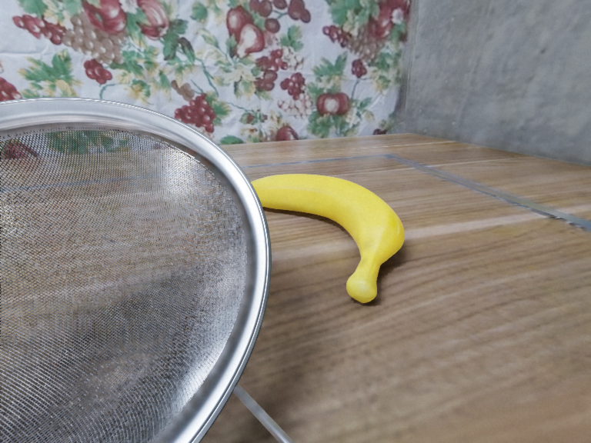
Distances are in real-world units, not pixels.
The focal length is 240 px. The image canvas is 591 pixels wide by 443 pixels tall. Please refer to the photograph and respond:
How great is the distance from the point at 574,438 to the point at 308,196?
0.570ft

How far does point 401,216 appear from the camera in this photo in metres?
0.22

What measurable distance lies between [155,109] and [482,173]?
64.9 cm

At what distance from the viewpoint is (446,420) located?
8.1 centimetres

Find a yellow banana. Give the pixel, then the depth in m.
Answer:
(278,191), 0.214 m

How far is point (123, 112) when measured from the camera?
103 millimetres

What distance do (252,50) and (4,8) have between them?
438mm

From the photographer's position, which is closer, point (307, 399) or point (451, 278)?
point (307, 399)

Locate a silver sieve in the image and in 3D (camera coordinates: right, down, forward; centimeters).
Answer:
(214, 372), at (-2.3, 4.4, 6.8)

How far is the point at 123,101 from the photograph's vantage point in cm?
52.5

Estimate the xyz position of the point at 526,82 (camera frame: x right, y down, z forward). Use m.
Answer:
(0.401, -0.241, 0.411)

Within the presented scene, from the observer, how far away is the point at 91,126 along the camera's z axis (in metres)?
0.10

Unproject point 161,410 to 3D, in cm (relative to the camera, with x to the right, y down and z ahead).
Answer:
(-4.2, 5.9, 7.4)

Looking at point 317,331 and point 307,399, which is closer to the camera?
point 307,399

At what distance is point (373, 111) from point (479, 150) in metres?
0.32

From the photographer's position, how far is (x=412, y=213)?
222mm

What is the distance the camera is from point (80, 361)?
0.10 metres

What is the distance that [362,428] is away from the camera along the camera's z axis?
0.08 meters

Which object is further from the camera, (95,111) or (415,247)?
(415,247)
